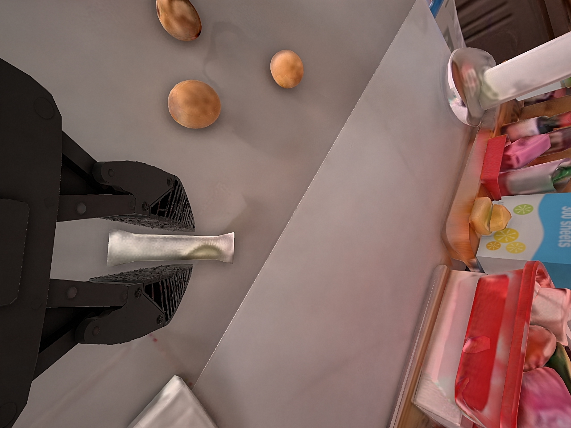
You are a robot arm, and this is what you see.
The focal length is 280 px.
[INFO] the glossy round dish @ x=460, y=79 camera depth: 492 mm
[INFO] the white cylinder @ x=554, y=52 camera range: 423 mm
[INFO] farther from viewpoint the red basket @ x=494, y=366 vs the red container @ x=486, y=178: the red container
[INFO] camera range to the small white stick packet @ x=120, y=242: 169 mm
